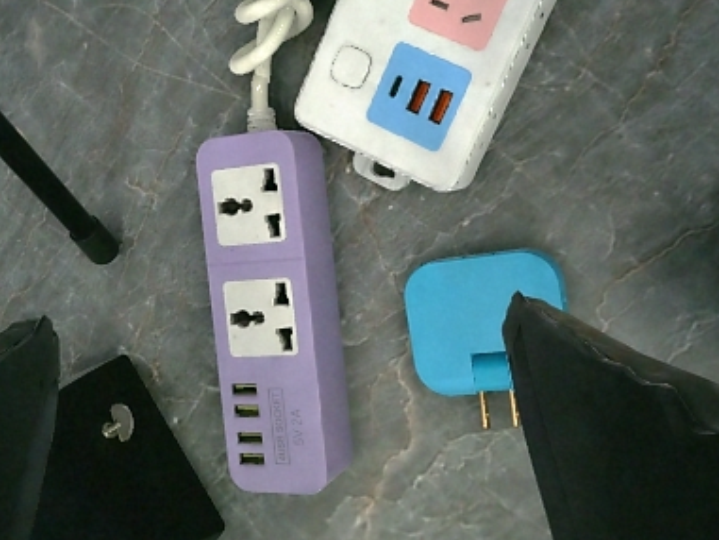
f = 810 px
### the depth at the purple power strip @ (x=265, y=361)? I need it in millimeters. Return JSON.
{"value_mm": 357}

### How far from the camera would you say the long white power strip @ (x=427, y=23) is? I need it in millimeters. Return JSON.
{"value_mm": 315}

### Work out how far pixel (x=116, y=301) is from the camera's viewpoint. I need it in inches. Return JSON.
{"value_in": 16.6}

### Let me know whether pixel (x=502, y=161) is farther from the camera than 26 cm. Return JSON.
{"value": true}

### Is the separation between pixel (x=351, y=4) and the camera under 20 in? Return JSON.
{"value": true}

